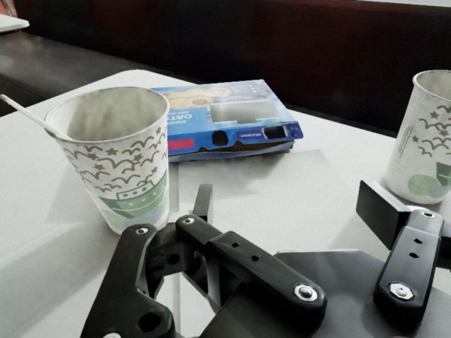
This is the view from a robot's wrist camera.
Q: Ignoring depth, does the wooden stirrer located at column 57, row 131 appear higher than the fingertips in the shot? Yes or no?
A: Yes.
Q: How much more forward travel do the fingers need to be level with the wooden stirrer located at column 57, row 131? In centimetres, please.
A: That'd be 1.4 centimetres.
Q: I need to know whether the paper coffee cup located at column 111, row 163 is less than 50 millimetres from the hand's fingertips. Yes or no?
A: no
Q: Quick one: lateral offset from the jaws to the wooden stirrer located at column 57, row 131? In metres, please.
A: Probably 0.143 metres left.
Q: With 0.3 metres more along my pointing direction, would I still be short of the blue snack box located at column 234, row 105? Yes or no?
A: no
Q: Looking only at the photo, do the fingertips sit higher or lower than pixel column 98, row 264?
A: In the photo, the fingertips appear higher than pixel column 98, row 264.
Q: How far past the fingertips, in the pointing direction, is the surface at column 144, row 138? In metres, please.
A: Roughly 0.024 metres.
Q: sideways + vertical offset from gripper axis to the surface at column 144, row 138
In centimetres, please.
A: It's 9.1 centimetres left and 2.6 centimetres up in the gripper's frame.
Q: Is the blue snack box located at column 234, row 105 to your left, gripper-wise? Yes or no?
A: yes
